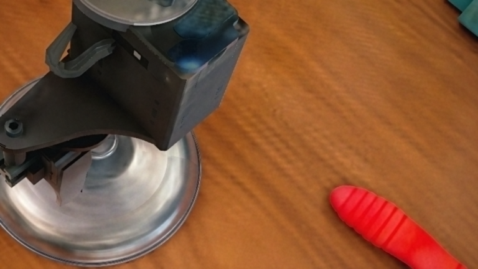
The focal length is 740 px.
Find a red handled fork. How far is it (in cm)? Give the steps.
Pixel: (386, 221)
Opposite edges: (384, 250), (409, 217)
Span in the image = √((409 - 384)² + (250 - 217)²) = 41 px
Real span ≈ 1.9 cm
Distance from the camera = focal length × real span / span in the image = 740 × 1.9 / 41 = 34.3 cm
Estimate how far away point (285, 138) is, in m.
0.35
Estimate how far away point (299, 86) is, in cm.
36.9
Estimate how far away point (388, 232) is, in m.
0.33
